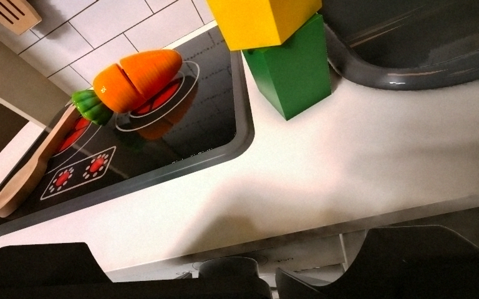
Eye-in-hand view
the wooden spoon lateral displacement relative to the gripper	6.6 inches to the left
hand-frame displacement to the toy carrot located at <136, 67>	2.9 inches to the left, 5.4 inches up and 2.7 inches forward
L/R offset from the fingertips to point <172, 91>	1.9 inches to the left
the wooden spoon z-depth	6.4 inches
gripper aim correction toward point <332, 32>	2.4 inches to the right and 6.1 inches up
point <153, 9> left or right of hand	left
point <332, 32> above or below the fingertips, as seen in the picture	above
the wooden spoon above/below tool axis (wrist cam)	1.7 inches up
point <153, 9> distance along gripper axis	7.3 inches
